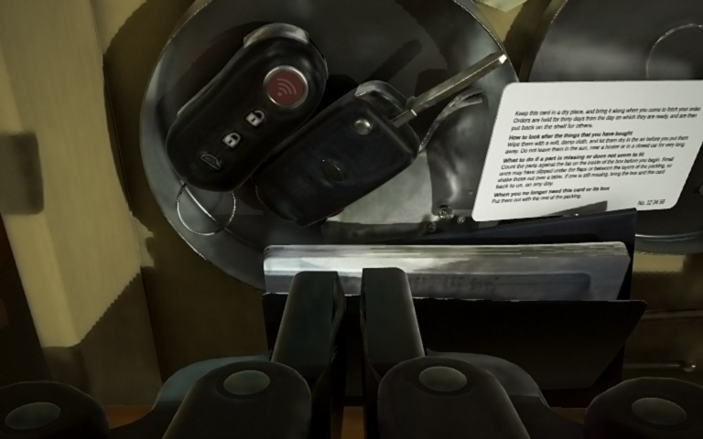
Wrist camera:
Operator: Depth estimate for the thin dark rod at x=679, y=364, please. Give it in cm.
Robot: I'd say 33.2 centimetres.
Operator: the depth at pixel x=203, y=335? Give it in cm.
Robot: It's roughly 33.0 centimetres from the lens.
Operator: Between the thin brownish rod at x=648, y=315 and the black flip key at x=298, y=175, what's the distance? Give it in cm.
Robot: The distance is about 16.3 centimetres.
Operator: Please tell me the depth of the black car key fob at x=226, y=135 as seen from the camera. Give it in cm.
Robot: Around 25.1 centimetres.
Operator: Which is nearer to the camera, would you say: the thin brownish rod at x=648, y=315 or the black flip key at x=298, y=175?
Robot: The black flip key is closer to the camera.
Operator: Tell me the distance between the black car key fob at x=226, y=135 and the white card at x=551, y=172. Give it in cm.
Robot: Looks like 11.1 centimetres.
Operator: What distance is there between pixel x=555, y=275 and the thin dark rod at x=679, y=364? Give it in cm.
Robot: They're about 11.3 centimetres apart.
